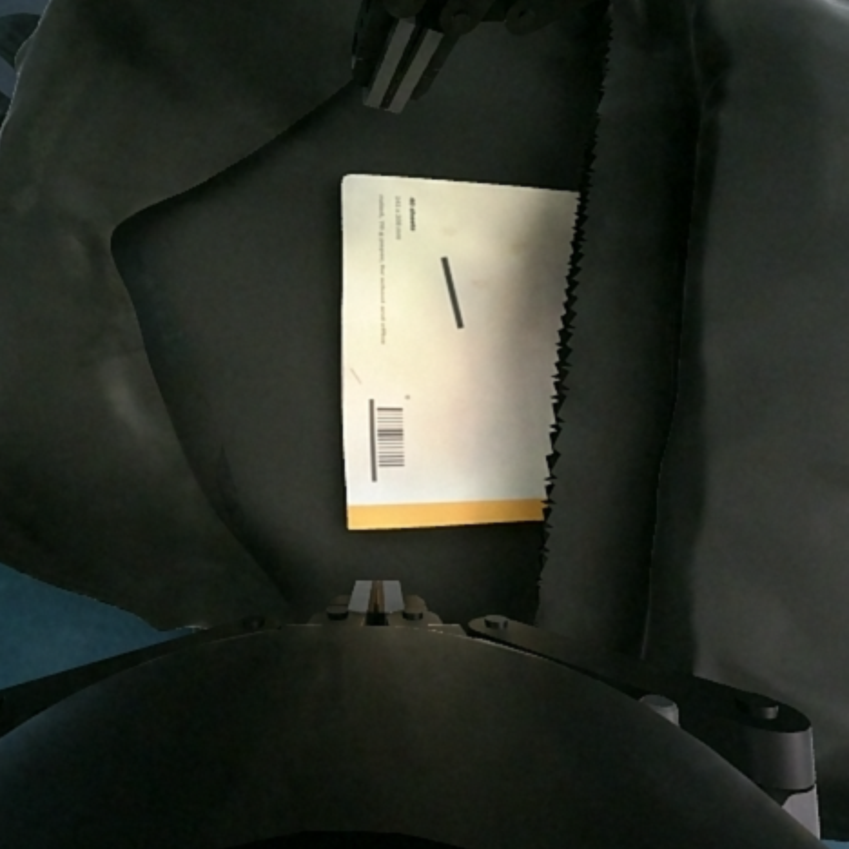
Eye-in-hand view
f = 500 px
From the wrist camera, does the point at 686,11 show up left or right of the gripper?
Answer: Right.
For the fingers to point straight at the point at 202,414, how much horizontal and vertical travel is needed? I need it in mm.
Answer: Left: 68 mm, up: 66 mm.
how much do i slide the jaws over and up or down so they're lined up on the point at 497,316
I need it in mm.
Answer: Right: 50 mm, up: 108 mm.
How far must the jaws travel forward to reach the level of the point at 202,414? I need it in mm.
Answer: About 36 mm.
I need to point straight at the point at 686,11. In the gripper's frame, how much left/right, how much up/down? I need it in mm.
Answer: Right: 109 mm, up: 207 mm.
